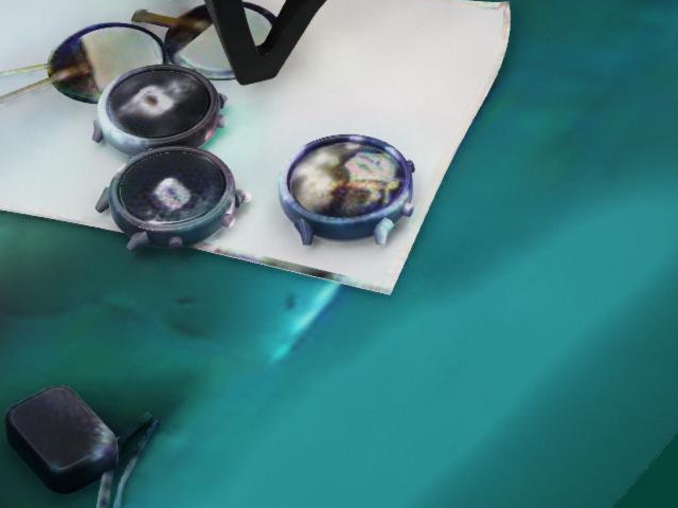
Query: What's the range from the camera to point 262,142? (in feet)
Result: It's about 4.0 ft away.
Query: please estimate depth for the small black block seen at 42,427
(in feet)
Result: Close to 3.6 ft.
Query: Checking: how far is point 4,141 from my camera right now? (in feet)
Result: It's 4.0 ft away.
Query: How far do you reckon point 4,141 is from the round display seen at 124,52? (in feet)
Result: Roughly 0.2 ft.
